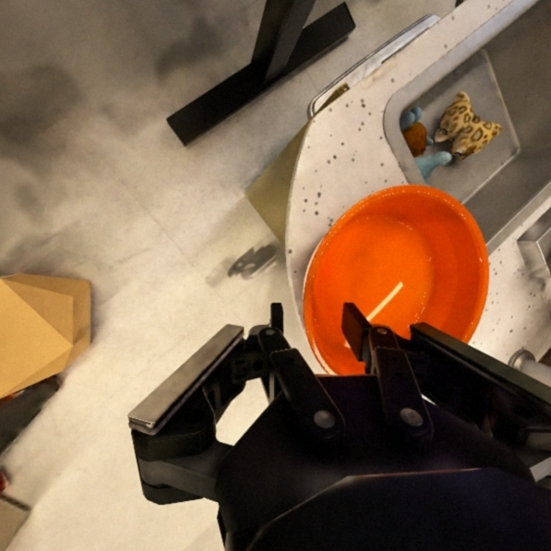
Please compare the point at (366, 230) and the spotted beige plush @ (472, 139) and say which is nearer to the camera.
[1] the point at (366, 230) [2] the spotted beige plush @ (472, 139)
[1] the point at (366, 230)
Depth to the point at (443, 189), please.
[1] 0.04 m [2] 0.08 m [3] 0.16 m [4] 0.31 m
[4] 0.31 m
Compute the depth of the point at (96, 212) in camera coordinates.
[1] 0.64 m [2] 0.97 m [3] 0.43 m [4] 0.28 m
[1] 0.64 m
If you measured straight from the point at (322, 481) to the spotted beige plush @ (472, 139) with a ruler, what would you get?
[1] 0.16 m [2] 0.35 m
[2] 0.35 m
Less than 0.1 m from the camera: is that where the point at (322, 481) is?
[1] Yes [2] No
[1] Yes
